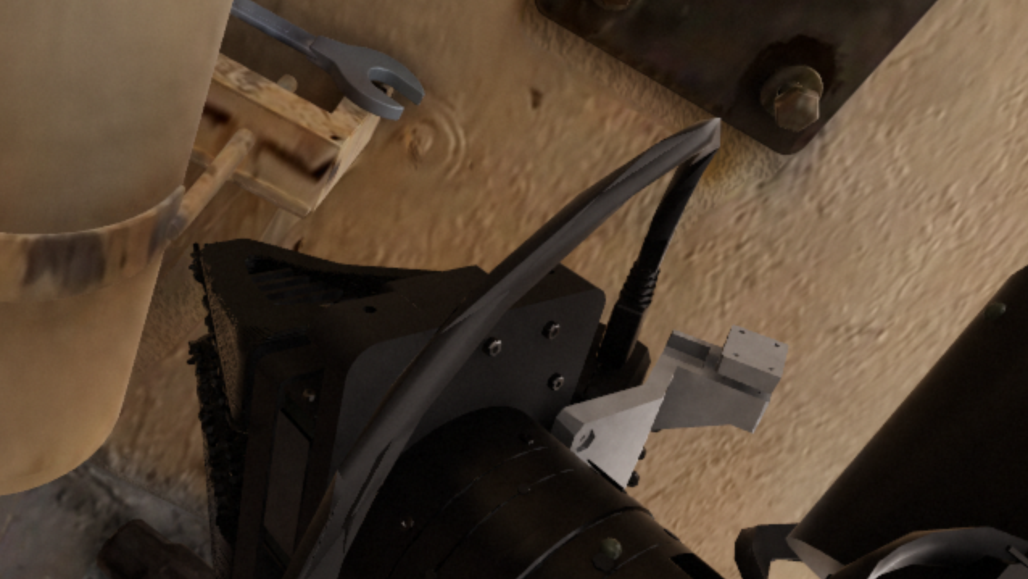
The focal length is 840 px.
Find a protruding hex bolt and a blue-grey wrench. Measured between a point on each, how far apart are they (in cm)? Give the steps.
Protruding hex bolt: pixel (793, 99), depth: about 27.9 cm
Blue-grey wrench: pixel (369, 65), depth: about 31.0 cm
Difference in the image plane: about 14.5 cm
Depth difference = 31.0 - 27.9 = 3.1 cm
Total distance = sqrt(difference in the image plane^2 + depth difference^2) = sqrt(14.5^2 + 3.1^2) = 14.8 cm
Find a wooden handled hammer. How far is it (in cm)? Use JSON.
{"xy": [136, 557], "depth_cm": 50.4}
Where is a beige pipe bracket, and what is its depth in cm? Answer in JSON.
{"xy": [305, 165], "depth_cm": 28.9}
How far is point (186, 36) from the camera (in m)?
0.197
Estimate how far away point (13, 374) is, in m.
0.250
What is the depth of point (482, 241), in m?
0.374
